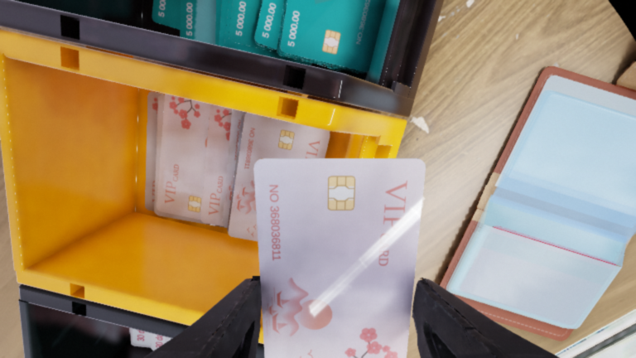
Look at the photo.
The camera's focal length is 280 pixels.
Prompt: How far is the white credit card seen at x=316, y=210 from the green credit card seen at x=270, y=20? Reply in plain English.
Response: ~123 millimetres

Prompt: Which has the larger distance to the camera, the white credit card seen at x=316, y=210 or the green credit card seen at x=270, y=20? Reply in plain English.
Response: The green credit card.

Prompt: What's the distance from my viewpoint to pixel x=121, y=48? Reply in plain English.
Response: Its depth is about 106 millimetres.

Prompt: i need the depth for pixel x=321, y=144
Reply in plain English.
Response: About 176 millimetres from the camera.

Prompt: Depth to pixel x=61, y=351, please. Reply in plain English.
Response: Depth: 173 millimetres.

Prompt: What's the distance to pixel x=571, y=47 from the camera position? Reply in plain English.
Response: Depth: 162 millimetres.

